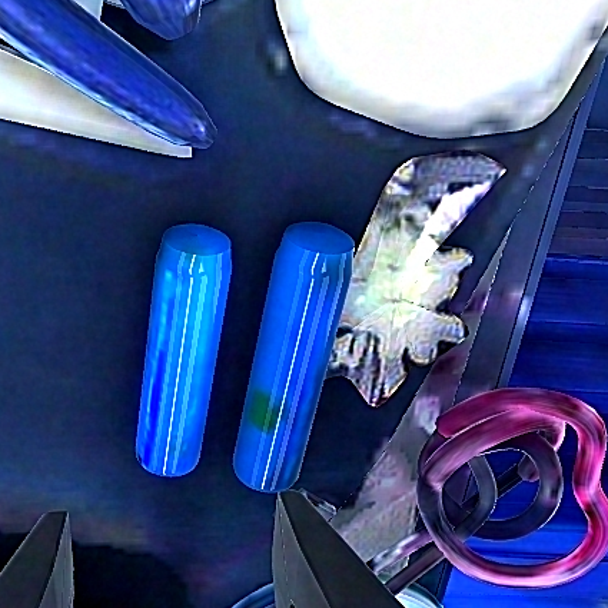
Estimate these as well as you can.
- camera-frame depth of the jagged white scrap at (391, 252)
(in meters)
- approximately 0.162 meters
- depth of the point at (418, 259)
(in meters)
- approximately 0.163 meters
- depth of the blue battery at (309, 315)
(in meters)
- approximately 0.153 meters
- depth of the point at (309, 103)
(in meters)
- approximately 0.149 meters
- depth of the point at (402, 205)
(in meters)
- approximately 0.159 meters
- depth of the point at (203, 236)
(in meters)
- approximately 0.150 meters
